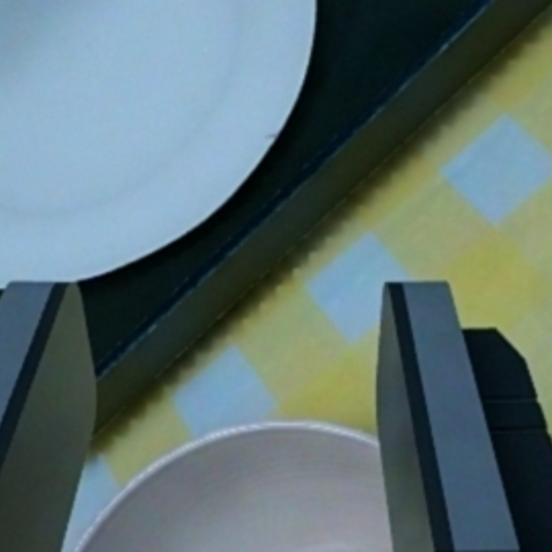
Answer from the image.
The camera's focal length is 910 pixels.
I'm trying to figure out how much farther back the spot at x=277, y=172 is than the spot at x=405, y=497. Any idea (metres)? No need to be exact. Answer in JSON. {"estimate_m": 0.21}
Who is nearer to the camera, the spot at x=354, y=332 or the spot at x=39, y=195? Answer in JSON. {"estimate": "spot at x=354, y=332"}
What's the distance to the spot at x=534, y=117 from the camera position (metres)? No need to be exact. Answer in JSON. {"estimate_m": 0.27}
